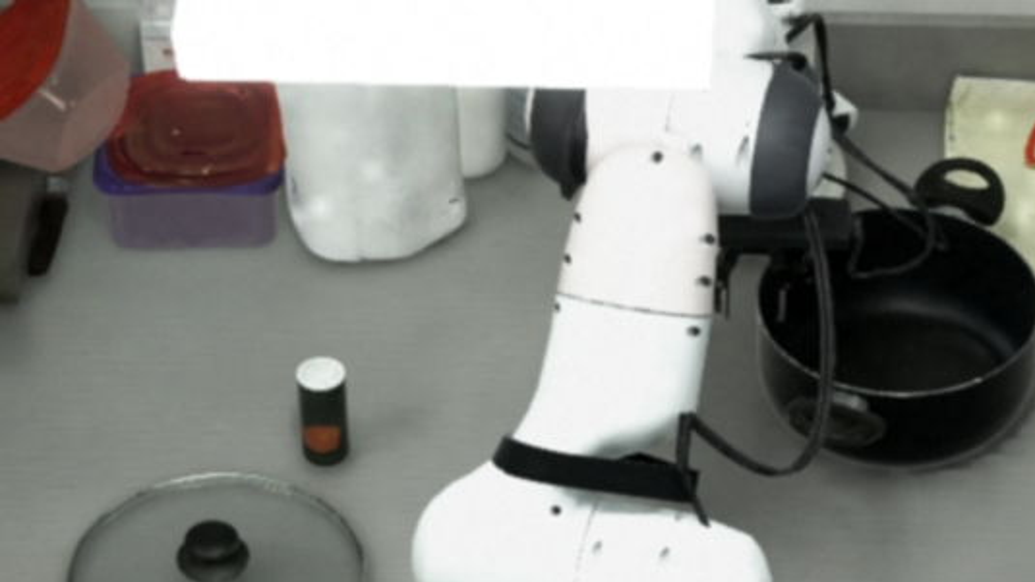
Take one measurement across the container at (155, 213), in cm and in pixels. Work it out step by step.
Actual size ≈ 14.5 cm
Edges: (110, 222), (276, 217)
Size in pixels = √((276 − 110)² + (222 − 217)²) = 166 px
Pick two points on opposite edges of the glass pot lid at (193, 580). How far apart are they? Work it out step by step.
Actual size ≈ 24.4 cm
Edges: (65, 580), (365, 580)
Size in pixels = 365 − 65 = 300 px
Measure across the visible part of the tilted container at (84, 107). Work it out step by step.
Actual size ≈ 13.2 cm
Edges: (34, 166), (109, 35)
Size in pixels = √((109 − 34)² + (166 − 35)²) = 151 px
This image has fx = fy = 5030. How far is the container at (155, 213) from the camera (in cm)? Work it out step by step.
Depth = focal length × actual size ÷ size in pixels = 5030 × 14.5 ÷ 166 = 439.4 cm
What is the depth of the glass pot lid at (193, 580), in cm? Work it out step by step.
Depth = focal length × actual size ÷ size in pixels = 5030 × 24.4 ÷ 300 = 409.1 cm
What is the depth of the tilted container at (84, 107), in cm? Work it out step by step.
Depth = focal length × actual size ÷ size in pixels = 5030 × 13.2 ÷ 151 = 439.7 cm
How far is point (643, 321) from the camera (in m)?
3.469
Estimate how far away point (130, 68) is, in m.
4.558
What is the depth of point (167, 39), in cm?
447.2
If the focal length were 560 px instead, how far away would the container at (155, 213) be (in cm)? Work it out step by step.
Depth = focal length × actual size ÷ size in pixels = 560 × 14.5 ÷ 166 = 48.9 cm
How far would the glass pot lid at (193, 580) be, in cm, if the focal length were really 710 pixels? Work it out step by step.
Depth = focal length × actual size ÷ size in pixels = 710 × 24.4 ÷ 300 = 57.7 cm
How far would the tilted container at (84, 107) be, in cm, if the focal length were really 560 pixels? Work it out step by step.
Depth = focal length × actual size ÷ size in pixels = 560 × 13.2 ÷ 151 = 49.0 cm
